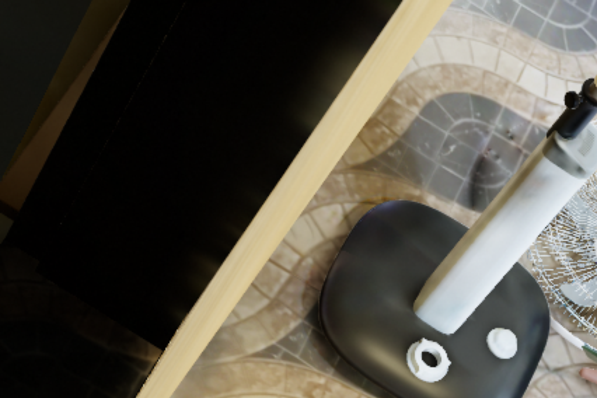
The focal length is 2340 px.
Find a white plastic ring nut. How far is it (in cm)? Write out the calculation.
Location: (432, 374)
Edges: (412, 344), (444, 376)
Apparent size = √((444 − 412)² + (376 − 344)²) = 45 px
Real size ≈ 6.7 cm
Depth = focal length × real size / apparent size = 2340 × 6.7 / 45 = 348.4 cm
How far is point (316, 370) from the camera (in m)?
3.424
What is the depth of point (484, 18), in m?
3.913
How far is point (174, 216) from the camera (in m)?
3.101
